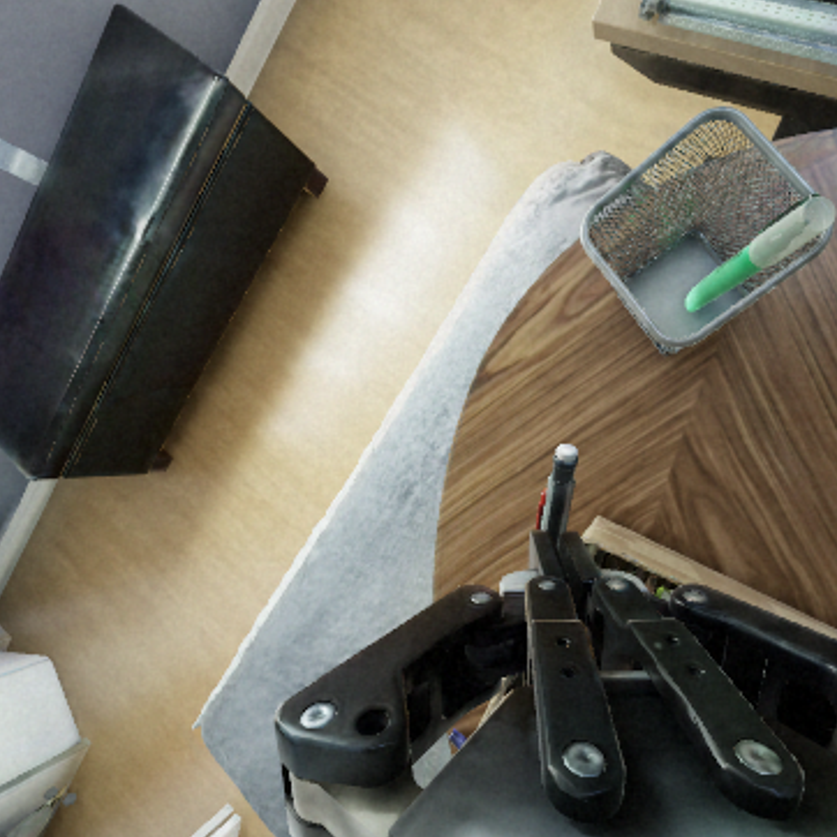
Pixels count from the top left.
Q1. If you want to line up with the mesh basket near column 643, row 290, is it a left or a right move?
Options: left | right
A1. right

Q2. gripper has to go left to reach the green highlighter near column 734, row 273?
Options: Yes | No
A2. No

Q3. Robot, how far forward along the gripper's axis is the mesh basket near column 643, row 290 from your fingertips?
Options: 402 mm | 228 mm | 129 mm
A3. 228 mm

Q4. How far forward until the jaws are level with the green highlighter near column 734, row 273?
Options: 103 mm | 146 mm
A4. 146 mm

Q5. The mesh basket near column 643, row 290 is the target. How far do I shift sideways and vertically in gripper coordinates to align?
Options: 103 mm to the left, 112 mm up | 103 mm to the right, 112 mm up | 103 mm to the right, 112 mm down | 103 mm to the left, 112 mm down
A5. 103 mm to the right, 112 mm up

